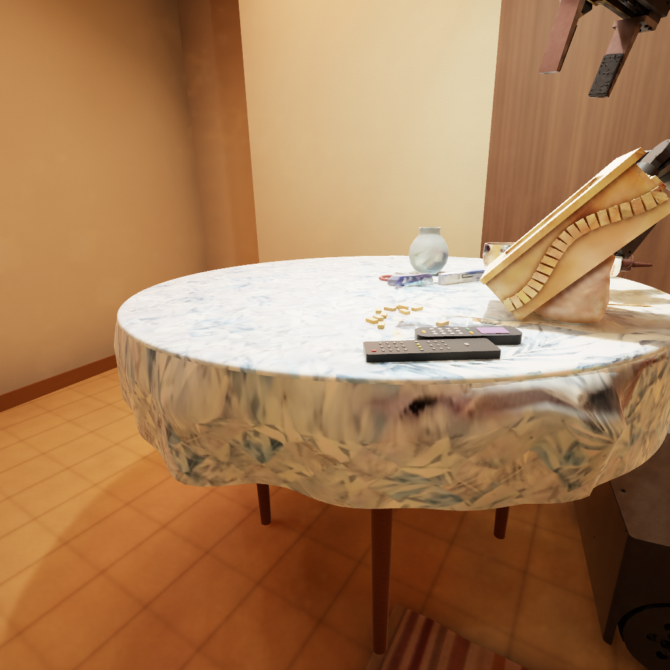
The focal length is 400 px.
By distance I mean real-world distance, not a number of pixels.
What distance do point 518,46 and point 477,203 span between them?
56.9 cm

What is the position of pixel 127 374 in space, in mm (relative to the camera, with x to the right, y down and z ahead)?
(-331, 63, 643)

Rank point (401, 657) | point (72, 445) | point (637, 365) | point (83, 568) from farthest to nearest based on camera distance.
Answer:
point (72, 445)
point (83, 568)
point (401, 657)
point (637, 365)

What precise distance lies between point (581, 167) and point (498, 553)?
4.516ft

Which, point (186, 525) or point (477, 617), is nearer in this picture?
point (477, 617)

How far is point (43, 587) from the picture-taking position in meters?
1.036

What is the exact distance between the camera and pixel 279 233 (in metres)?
2.198

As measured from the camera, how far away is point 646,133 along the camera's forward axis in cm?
138.7

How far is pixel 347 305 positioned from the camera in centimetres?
76.0

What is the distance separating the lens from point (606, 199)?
53.8cm

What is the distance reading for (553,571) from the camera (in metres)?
1.048

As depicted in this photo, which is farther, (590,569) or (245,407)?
(590,569)

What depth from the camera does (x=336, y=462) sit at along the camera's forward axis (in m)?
0.458

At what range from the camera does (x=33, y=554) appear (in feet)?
3.738

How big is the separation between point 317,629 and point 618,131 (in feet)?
5.949

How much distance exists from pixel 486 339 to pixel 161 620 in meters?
0.996

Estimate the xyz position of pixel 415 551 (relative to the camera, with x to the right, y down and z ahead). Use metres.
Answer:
(0.225, 0.602, 1.119)
